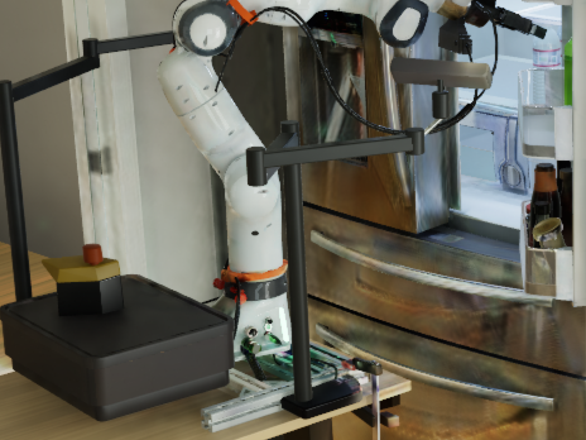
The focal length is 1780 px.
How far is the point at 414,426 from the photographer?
4.161 m

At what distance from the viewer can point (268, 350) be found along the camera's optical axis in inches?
140.42

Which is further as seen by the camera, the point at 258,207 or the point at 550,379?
the point at 550,379

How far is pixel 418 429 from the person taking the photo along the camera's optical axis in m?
4.153

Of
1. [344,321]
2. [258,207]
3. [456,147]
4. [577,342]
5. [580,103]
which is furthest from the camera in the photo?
[344,321]

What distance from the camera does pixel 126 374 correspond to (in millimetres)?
3283

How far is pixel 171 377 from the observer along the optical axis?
3.341 m

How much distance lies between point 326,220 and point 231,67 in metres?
0.524

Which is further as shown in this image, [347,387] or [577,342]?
[577,342]

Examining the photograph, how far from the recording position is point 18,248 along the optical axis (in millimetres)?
3601

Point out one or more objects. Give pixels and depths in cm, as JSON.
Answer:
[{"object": "emergency stop box", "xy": [82, 287], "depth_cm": 346.5}]

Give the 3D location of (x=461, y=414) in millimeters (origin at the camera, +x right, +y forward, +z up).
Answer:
(383, 4039, -440)

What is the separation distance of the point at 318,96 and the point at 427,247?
1.623 feet

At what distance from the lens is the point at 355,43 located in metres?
4.004

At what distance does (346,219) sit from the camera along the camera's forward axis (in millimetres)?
4174

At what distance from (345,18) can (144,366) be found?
1085 millimetres

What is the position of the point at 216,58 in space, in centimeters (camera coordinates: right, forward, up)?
(-19.4, 453.6, 40.9)

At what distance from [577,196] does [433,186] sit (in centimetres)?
75.3
